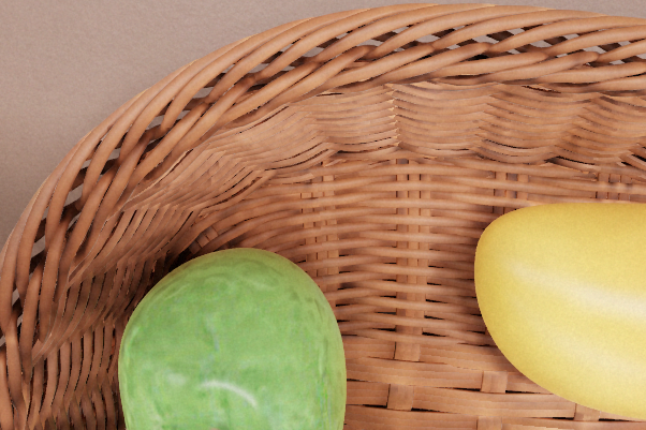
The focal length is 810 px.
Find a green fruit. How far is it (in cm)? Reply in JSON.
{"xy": [230, 356], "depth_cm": 19.6}
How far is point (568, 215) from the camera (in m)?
0.225
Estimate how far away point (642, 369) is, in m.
0.215
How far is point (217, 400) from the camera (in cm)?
19.4
